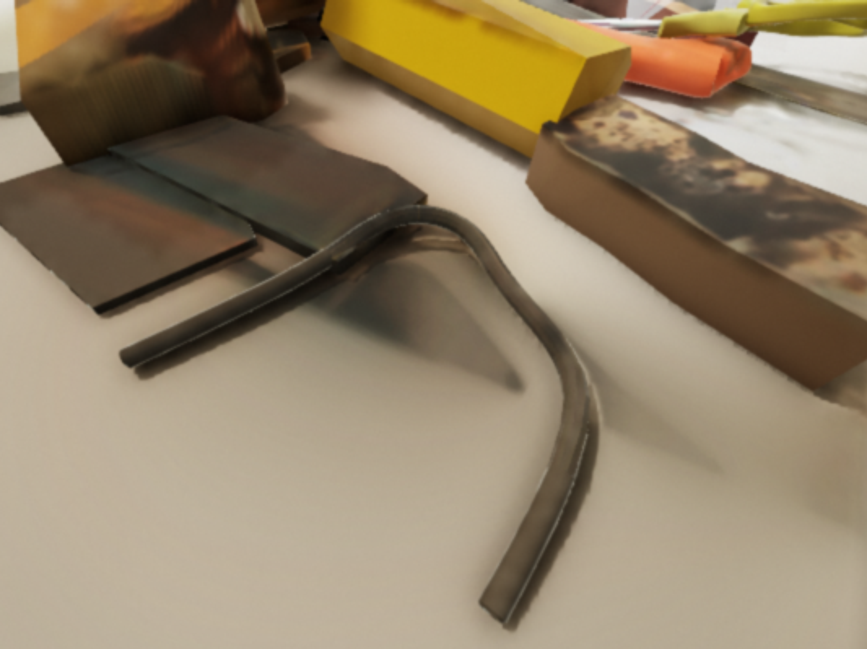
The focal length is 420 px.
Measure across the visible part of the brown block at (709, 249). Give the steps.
Physical span ≈ 5.7 cm
Edges: (684, 308), (748, 162)
Apparent span = √((748 - 684)² + (308 - 162)²) = 159 px
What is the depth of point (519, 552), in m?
0.100
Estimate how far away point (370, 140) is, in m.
0.220
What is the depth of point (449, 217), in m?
0.162
